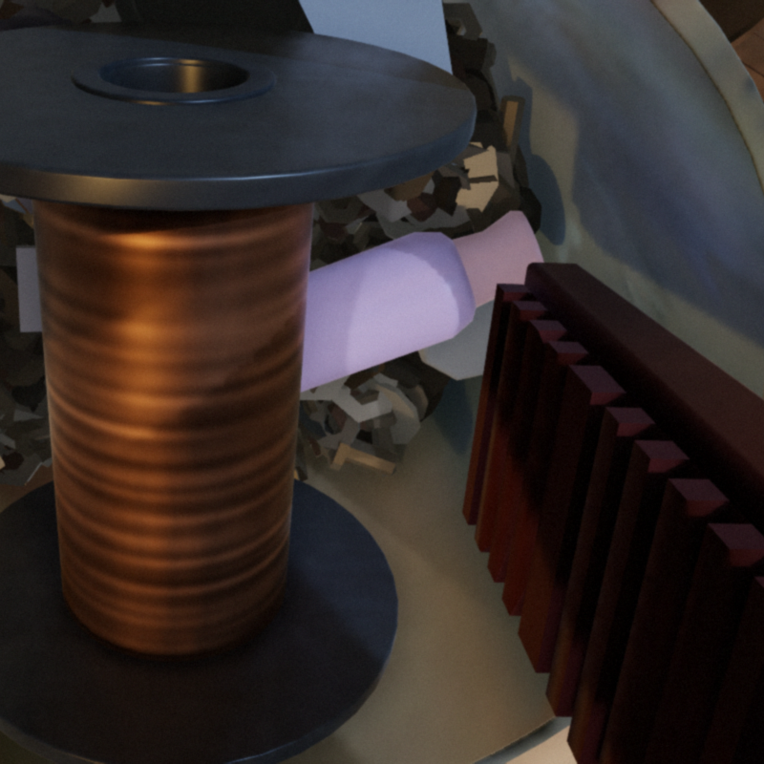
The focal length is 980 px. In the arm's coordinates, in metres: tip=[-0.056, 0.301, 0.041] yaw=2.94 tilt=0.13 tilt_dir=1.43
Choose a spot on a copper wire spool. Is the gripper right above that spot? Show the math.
Copper wire spool: pixel (202, 509)
Where the gripper would land: (185, 319)
Error right in the picture: about 0.002 m
Error up in the picture: about -0.022 m
Picture right, in the arm's axes = (cos(yaw), sin(yaw)) = (cos(2.94), sin(2.94)) = (-0.980, 0.200)
Picture up, in the arm's axes = (-sin(yaw), cos(yaw)) = (-0.200, -0.980)
Move = error right * picture right + error up * picture up = 0.002 * (-0.980, 0.200) + (-0.022) * (-0.200, -0.980) = (0.002, 0.022) m
New position = tip + move = (-0.056, 0.301) + (0.002, 0.022) = (-0.054, 0.323) m
Distance to move = sqrt(0.002^2 + 0.022^2) = 0.022 m
Lined up (within 0.02 m)? 0.022 >= 0.02, so no
